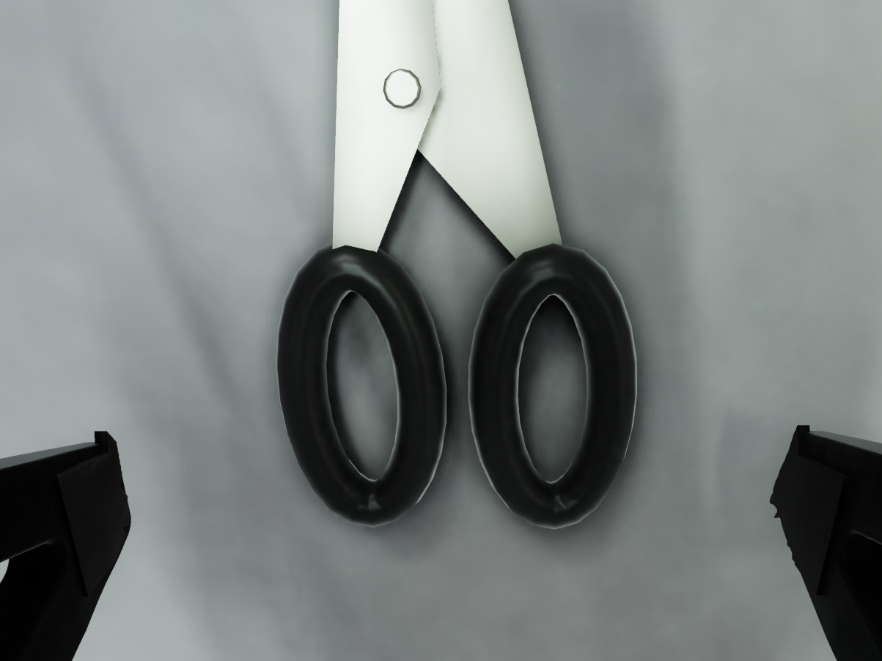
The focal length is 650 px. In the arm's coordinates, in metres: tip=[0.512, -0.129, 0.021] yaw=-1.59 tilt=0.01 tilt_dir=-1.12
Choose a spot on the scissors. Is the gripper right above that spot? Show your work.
Scissors: at (443, 78)
Going straight down, the gripper lands at: (454, 377)
Offset right in the image ≈ -0.002 m
Offset up in the image ≈ 0.054 m
Image right, in the arm's axes = (cos(yaw), sin(yaw)) = (cos(-1.59), sin(-1.59)) = (-0.019, -1.000)
Image up, in the arm's axes = (-sin(yaw), cos(yaw)) = (1.000, -0.019)
Move = offset right × image right + offset up × image up = -0.002 × (-0.019, -1.000) + 0.054 × (1.000, -0.019) = (0.054, 0.001) m
New position = tip + move = (0.512, -0.129) + (0.054, 0.001) = (0.566, -0.128) m
Distance to move = √(0.054² + 0.001²) = 0.054 m
Lined up (within 0.02 m)? 0.054 ≥ 0.02, so no
